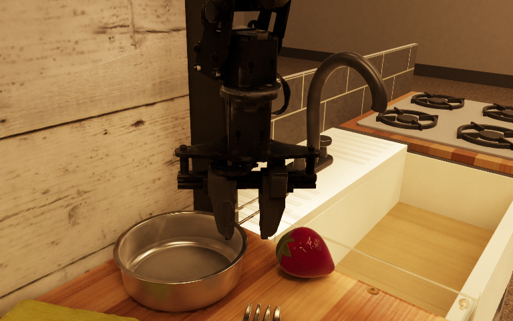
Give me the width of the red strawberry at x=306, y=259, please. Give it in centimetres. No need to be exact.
4
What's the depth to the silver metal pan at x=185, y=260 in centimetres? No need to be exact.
35
